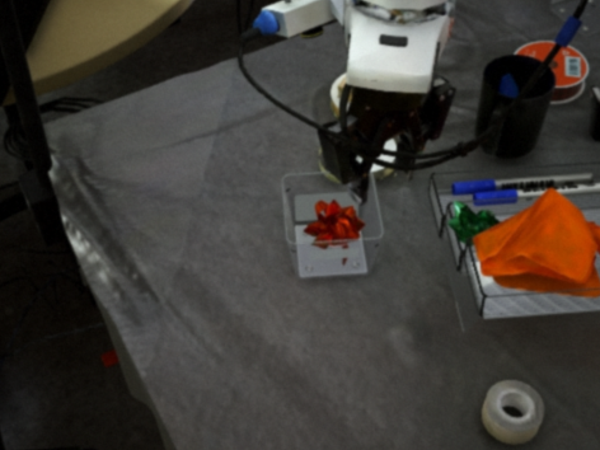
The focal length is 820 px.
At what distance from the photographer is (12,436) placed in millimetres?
1559

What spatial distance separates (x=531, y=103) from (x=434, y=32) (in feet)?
1.145

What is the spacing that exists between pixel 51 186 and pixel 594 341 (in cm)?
66.2

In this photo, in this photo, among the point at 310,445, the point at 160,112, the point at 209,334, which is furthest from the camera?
the point at 160,112

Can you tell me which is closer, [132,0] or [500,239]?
[500,239]

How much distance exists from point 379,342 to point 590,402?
210 millimetres

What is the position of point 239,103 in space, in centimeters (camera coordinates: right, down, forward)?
(-8.0, -16.1, 108.7)

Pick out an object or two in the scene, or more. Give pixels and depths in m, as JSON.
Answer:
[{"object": "marker", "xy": [531, 182], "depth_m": 0.952}, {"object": "orange cloth", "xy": [565, 262], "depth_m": 0.725}, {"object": "clear tape roll", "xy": [516, 397], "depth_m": 0.772}]

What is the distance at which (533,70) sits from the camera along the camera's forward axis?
98.2 cm

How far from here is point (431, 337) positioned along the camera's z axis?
2.753 feet

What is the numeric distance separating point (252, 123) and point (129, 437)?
0.775m

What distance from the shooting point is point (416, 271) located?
897 millimetres

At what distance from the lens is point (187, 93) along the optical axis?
3.616 ft

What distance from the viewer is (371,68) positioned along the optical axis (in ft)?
1.990

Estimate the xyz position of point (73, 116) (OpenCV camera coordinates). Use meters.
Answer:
(-0.298, -0.143, 1.075)

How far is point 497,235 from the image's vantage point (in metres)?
0.780

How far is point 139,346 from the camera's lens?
838 millimetres

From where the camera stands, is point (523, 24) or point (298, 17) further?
point (523, 24)
